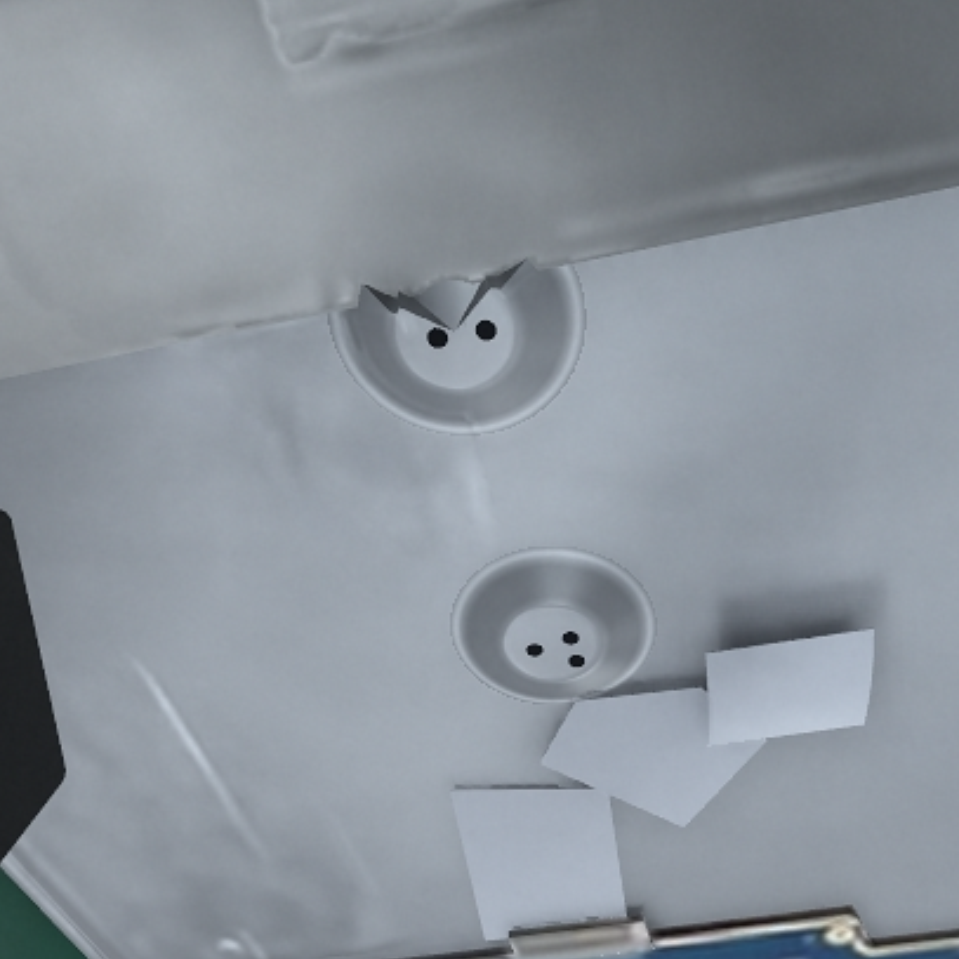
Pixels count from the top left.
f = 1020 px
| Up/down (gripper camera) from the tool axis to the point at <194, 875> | down |
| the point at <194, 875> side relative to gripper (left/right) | left |
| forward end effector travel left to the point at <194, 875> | 13.3 cm |
